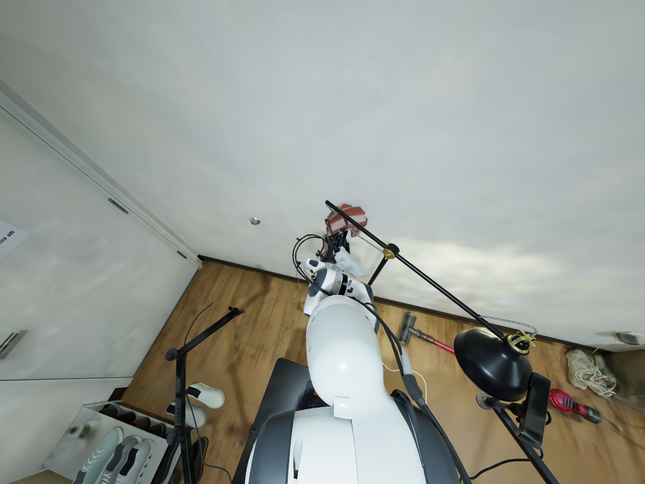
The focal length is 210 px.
The distance from the camera to the stick vacuum at (x=568, y=405) is 1.25 m.
From the lens, the black lamp stand at (x=496, y=377) is about 0.58 m away.
Relative to the camera, pixel (x=408, y=264) sits at a depth of 0.69 m.
Measured point to point, the stick vacuum at (x=568, y=405) and the black lamp stand at (x=496, y=377) are 1.32 m apart.
Pixel (x=224, y=243) has a depth from the camera of 1.63 m.
Of pixel (x=48, y=278) and pixel (x=27, y=43), the one nearer the lens is pixel (x=27, y=43).
